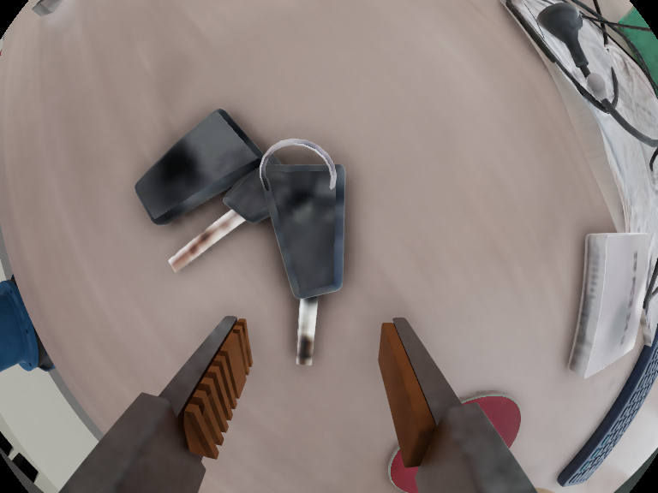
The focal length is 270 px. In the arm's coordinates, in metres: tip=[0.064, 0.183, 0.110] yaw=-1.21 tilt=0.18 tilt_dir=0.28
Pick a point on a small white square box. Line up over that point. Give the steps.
Small white square box: at (602, 336)
Spot straight below the gripper: (317, 307)
Error right in the image ≈ 0.174 m
Error up in the image ≈ -0.029 m
Image right, in the arm's axes = (cos(yaw), sin(yaw)) = (cos(-1.21), sin(-1.21)) = (0.353, -0.936)
Image up, in the arm's axes = (-sin(yaw), cos(yaw)) = (0.936, 0.353)
Move = error right × image right + error up × image up = 0.174 × (0.353, -0.936) + (-0.029) × (0.936, 0.353) = (0.034, -0.173) m
New position = tip + move = (0.064, 0.183) + (0.034, -0.173) = (0.098, 0.010) m
Distance to move = √(0.034² + (-0.173)²) = 0.176 m
Lined up before the move (within 0.02 m)? 0.176 ≥ 0.02, so no
